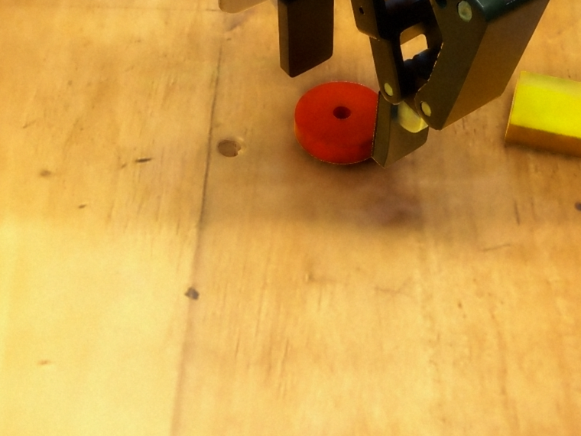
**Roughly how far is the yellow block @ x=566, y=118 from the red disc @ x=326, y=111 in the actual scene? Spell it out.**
Ninety-one millimetres

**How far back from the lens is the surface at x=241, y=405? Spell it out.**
Three hundred twenty millimetres

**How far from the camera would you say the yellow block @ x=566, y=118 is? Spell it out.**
Three hundred eighty-four millimetres

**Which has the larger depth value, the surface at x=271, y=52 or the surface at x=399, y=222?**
The surface at x=271, y=52

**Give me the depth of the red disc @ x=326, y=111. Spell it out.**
Three hundred eighty-eight millimetres

